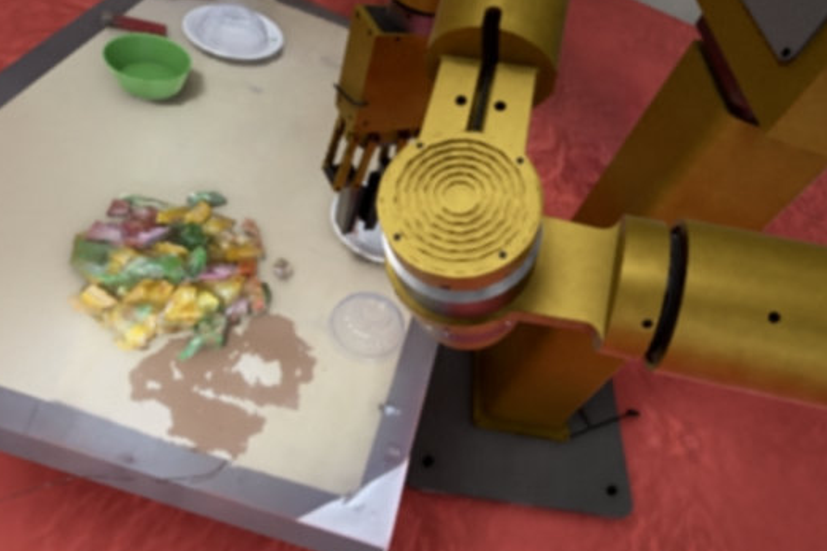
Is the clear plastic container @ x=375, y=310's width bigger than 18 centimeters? no
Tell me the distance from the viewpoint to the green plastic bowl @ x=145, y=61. Around 76.7 centimeters.
